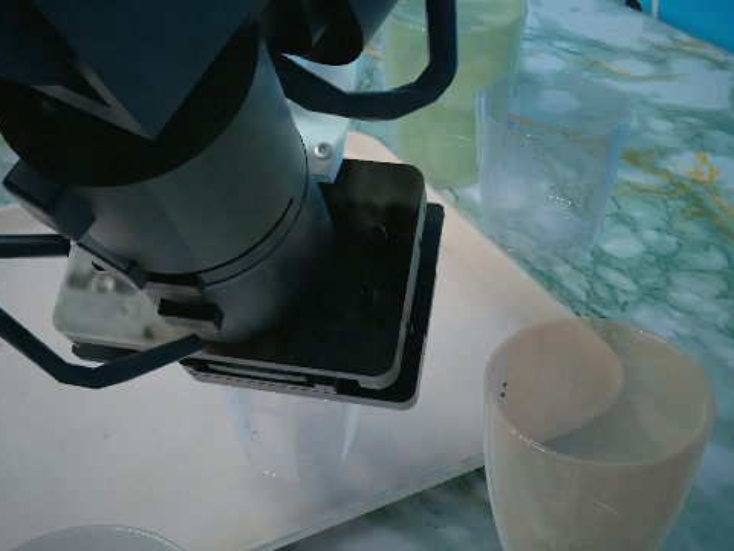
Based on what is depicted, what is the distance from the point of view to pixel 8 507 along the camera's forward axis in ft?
1.346

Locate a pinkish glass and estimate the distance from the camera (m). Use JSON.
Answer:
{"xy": [613, 449], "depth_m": 0.402}

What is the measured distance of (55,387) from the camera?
0.466 m

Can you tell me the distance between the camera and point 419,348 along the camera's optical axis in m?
0.318

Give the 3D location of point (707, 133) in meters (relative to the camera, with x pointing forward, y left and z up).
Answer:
(0.656, -0.204, 0.085)

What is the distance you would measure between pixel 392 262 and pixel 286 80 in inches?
2.60

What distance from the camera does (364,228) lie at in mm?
313

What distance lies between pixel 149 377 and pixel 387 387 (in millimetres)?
187

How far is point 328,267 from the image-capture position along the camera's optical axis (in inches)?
12.08

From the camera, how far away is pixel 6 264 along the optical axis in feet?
1.778

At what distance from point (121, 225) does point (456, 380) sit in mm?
265

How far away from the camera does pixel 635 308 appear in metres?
0.516

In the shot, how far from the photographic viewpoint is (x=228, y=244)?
9.67 inches

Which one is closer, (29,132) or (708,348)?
(29,132)

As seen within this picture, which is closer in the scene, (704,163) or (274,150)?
(274,150)

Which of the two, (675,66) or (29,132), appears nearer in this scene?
(29,132)

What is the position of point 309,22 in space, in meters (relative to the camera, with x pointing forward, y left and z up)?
(0.240, 0.013, 0.056)

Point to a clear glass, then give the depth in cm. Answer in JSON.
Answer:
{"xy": [577, 146], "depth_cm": 49.0}

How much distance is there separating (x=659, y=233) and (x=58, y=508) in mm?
332
